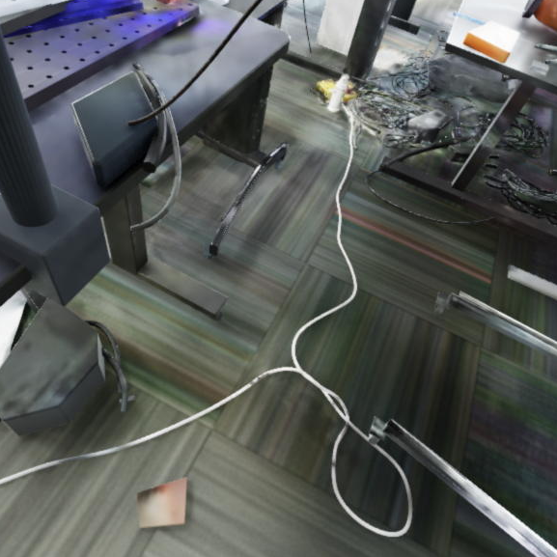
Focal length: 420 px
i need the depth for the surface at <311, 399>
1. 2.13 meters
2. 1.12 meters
2
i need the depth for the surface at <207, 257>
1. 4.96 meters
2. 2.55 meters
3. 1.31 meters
3
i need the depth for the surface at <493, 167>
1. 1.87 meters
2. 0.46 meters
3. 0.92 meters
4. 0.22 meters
1
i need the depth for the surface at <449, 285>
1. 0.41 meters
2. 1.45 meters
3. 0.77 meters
2
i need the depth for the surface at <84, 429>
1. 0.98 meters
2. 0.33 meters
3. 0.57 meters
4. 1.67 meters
1
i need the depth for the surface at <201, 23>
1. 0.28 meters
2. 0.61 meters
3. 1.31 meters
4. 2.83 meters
2
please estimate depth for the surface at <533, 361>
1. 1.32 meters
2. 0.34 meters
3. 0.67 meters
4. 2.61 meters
1
